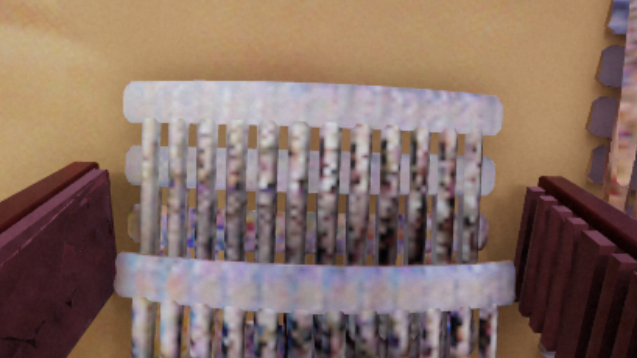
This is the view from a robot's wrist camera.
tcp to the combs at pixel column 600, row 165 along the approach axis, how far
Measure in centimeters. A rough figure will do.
1 cm ahead.
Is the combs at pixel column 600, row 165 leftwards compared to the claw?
No.
